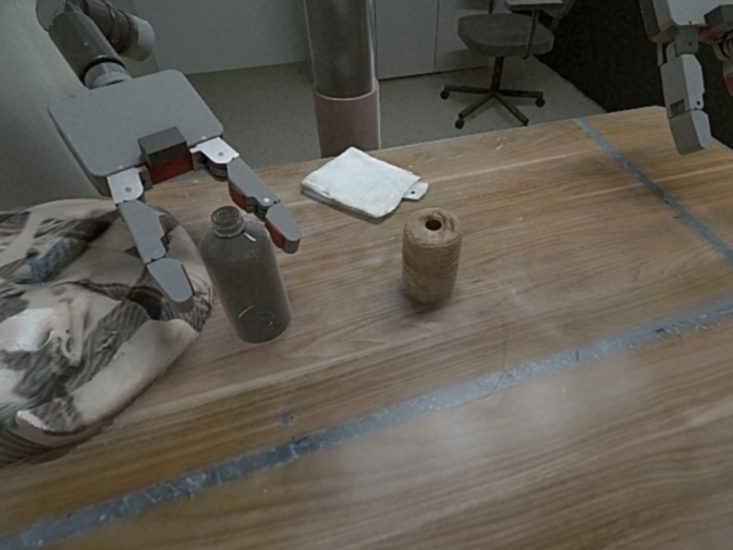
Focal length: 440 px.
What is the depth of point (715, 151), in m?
0.80
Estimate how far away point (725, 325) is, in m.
0.53
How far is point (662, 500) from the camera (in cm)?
39.0
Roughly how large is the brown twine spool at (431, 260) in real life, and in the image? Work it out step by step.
True size: about 11.9 cm
Endpoints: (430, 303), (433, 208)
Apparent size = sqrt((433 - 430)^2 + (303 - 208)^2) = 95 px
